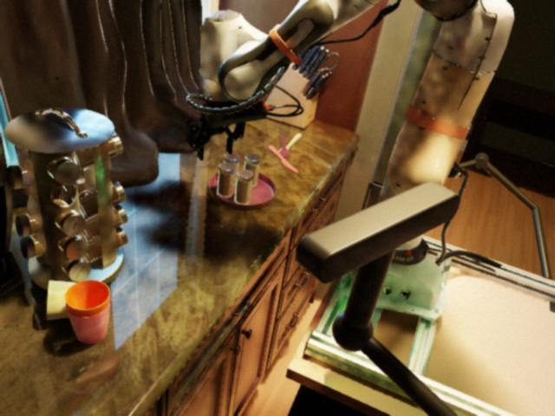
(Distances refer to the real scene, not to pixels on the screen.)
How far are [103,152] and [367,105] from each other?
3.764 feet

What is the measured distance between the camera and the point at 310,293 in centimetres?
219.0

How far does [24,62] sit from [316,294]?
163.5cm

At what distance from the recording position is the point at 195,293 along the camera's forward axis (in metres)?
1.074

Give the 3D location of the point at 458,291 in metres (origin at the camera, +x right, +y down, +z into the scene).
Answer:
(0.451, 0.209, 1.238)

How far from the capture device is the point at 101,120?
37.00 inches

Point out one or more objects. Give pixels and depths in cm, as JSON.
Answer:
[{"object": "cup", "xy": [94, 299], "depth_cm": 94.8}]

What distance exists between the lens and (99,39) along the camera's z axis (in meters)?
1.273

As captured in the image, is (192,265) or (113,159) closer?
(192,265)

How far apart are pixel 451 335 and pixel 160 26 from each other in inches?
47.95

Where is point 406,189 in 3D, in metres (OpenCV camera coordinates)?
(0.228, -0.033, 0.878)

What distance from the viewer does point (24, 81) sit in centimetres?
116.0

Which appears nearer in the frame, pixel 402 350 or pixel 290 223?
pixel 402 350

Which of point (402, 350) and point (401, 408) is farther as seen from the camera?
point (402, 350)

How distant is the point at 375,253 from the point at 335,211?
165.5 cm

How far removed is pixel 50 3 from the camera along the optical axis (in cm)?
112.6

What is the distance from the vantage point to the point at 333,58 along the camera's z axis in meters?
1.765

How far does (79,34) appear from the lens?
123.3 cm
